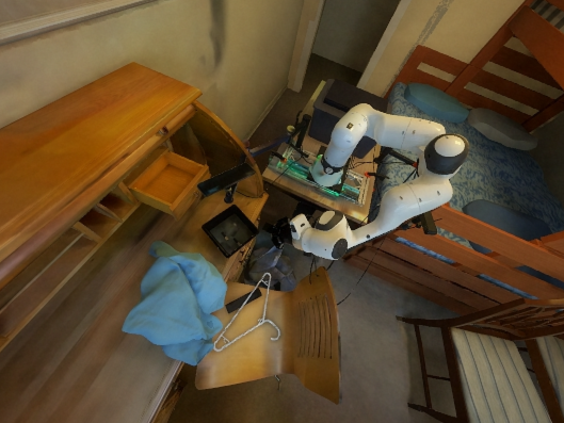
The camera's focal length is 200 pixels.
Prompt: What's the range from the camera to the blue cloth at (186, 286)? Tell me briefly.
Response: I'd say 26.1 inches.

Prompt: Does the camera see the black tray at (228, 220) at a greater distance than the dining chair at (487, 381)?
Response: no

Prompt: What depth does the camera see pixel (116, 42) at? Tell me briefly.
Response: It's about 24.7 inches away.

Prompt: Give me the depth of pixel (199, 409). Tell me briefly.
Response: I'd estimate 47.5 inches.

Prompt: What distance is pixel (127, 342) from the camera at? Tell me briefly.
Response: Depth: 26.0 inches.

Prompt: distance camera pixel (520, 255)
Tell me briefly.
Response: It's roughly 38.4 inches from the lens.

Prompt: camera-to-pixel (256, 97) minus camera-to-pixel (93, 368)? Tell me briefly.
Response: Pixel (256, 97) is farther by 53.0 inches.

